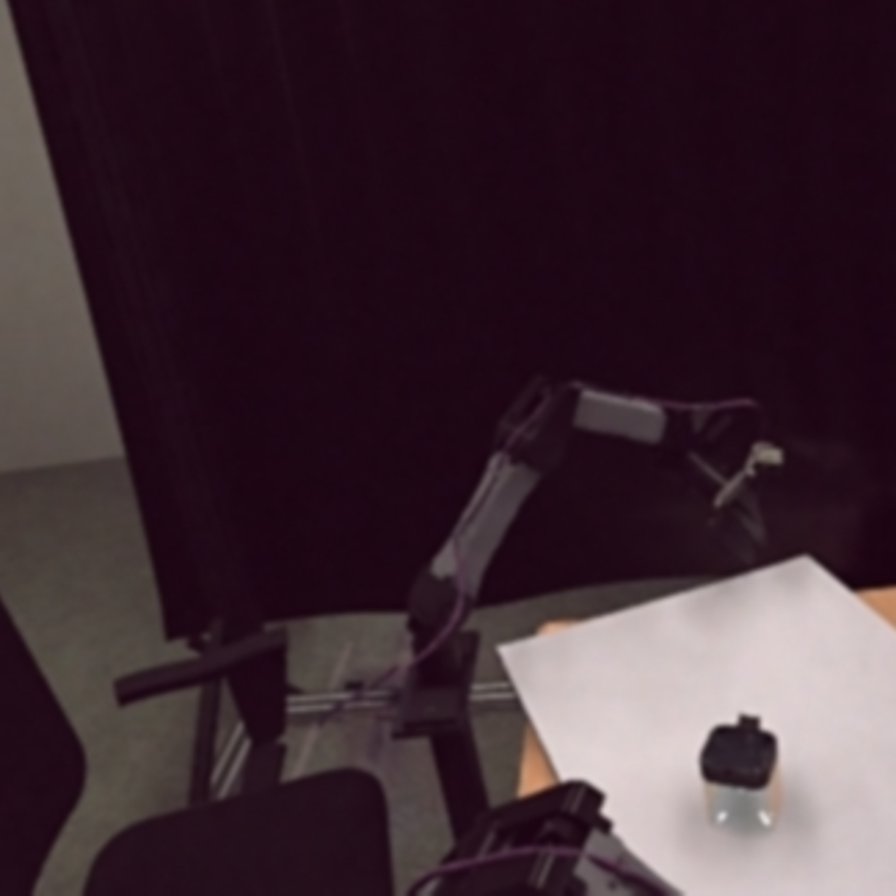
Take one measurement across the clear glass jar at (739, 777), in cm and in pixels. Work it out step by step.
Actual size ≈ 8.2 cm
Edges: (703, 781), (779, 773)
Size in pixels = √((779 - 703)² + (781 - 773)²) = 76 px
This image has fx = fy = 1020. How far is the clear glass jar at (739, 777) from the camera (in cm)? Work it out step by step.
Depth = focal length × actual size / size in pixels = 1020 × 8.2 / 76 = 110.1 cm
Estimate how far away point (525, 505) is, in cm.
286.2
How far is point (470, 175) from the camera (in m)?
2.595
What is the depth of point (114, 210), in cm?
210.3
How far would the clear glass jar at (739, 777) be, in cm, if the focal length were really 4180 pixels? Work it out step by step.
Depth = focal length × actual size / size in pixels = 4180 × 8.2 / 76 = 451.0 cm
